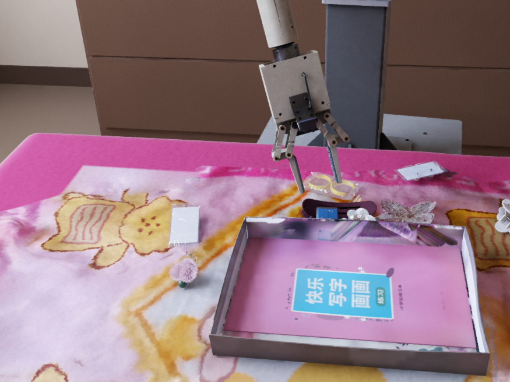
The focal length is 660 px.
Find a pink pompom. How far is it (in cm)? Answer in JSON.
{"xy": [179, 272], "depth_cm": 86.8}
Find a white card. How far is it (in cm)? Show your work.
Location: (187, 234)
Endpoints: (170, 224), (199, 226)
Apparent span = √((199 - 170)² + (226 - 224)²) = 29 px
True span ≈ 4.4 cm
Depth = focal length · true span / apparent span = 660 · 4.4 / 29 = 100.1 cm
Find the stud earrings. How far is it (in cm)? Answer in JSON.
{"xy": [428, 169], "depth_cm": 109.1}
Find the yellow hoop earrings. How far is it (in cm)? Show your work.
Location: (313, 183)
Endpoints: (304, 179), (356, 192)
Apparent span = √((356 - 304)² + (192 - 179)²) = 54 px
True span ≈ 9.0 cm
Depth = focal length · true span / apparent span = 660 · 9.0 / 54 = 110.0 cm
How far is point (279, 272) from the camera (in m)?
0.89
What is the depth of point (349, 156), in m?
1.17
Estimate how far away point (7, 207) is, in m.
1.06
